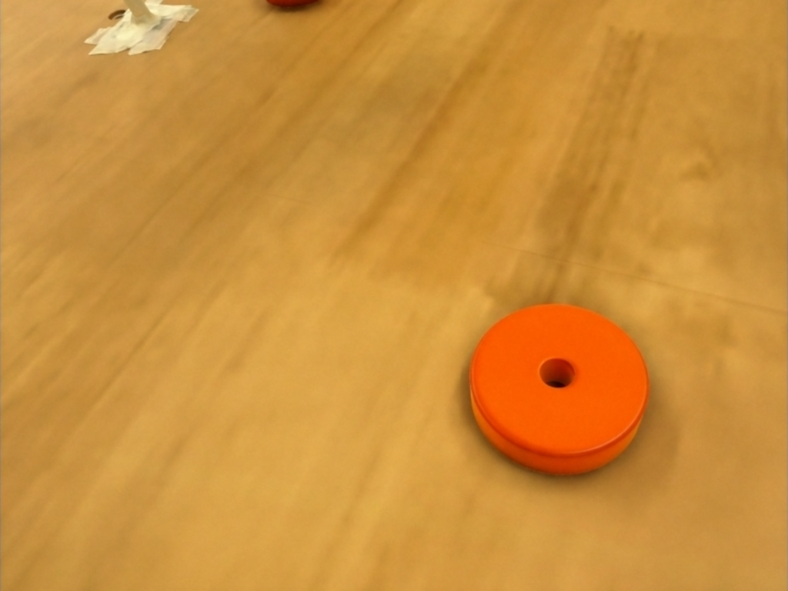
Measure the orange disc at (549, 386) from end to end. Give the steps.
True size: about 3.6 cm
Endpoints: (471, 360), (641, 417)
Size in pixels = sqrt((641 - 471)^2 + (417 - 360)^2) = 179 px
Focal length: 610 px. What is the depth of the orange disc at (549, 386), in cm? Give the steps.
Distance from the camera = focal length * true size / size in pixels = 610 * 3.6 / 179 = 12.3 cm
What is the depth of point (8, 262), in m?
0.19
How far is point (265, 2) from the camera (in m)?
0.28
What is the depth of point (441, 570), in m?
0.12
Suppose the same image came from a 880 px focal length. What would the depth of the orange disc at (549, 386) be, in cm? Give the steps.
Distance from the camera = focal length * true size / size in pixels = 880 * 3.6 / 179 = 17.7 cm
